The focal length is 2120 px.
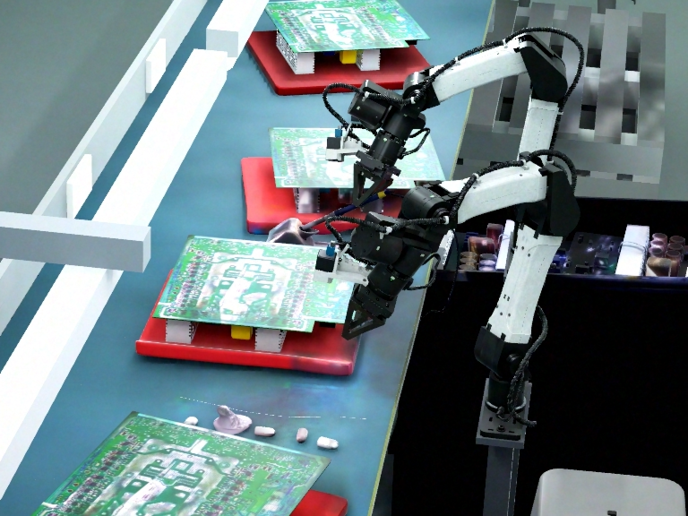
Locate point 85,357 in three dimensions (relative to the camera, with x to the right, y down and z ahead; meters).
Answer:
(-0.456, 0.176, 3.742)

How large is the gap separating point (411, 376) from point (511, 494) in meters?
0.342

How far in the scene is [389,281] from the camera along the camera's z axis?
3362mm

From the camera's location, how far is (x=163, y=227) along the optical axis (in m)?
4.238

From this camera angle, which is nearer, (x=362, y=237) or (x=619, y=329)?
(x=362, y=237)

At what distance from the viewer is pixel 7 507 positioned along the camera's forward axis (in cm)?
330.0

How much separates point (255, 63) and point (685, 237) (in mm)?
1110

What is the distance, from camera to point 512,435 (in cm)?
353.7

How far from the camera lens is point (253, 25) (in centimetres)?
297.4

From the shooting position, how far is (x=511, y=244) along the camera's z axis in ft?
13.875

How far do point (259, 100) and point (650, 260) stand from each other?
38.76 inches

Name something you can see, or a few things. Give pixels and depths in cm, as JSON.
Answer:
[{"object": "green circuit board", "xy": [233, 282], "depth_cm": 383.3}]

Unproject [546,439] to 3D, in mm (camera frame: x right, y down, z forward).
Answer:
(439, 393, 4591)

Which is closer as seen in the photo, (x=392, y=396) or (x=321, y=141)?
(x=392, y=396)

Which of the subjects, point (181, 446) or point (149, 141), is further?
point (181, 446)

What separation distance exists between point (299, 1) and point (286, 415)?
6.140 ft

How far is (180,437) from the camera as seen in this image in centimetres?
333.6

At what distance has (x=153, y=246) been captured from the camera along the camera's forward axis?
4158 millimetres
